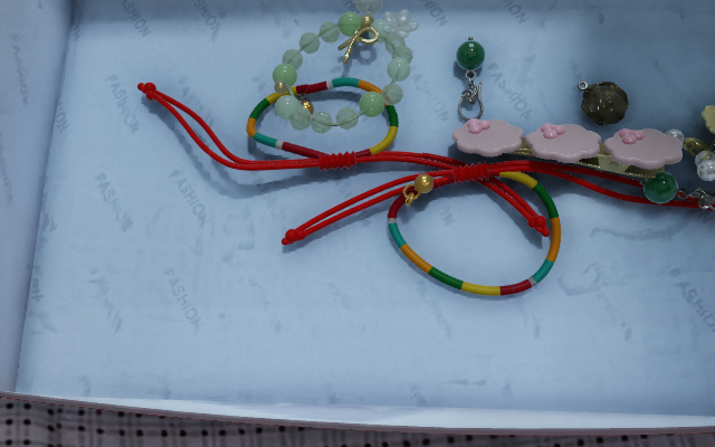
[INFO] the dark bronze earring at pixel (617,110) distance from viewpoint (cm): 25.8
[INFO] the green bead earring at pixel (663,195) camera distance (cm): 24.1
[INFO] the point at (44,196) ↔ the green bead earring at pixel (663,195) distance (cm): 20.5
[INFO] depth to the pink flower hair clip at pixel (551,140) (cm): 24.7
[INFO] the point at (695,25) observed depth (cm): 26.6
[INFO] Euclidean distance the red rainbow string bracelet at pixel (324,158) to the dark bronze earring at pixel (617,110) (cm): 9.7
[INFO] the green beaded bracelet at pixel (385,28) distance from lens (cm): 27.0
